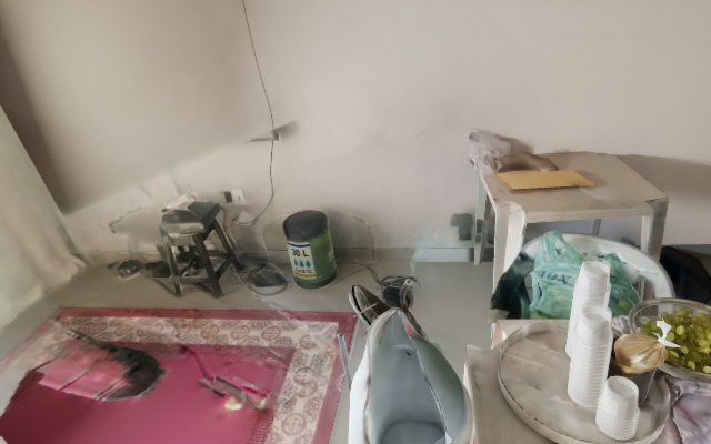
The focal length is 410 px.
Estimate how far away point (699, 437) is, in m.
0.857
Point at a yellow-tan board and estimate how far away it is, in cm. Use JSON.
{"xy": [560, 179], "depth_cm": 197.9}
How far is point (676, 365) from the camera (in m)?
0.927
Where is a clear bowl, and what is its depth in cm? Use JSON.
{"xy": [636, 312], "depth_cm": 108.8}
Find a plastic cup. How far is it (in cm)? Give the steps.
Pixel: (594, 319)
Opposite edges: (593, 301), (593, 343)
Size in the image = 343 - 301 = 42 px
Physical size ~ 8.8 cm
Distance = focal length * physical size / size in the image = 410 * 8.8 / 42 = 85.9 cm
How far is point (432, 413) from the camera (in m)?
1.223
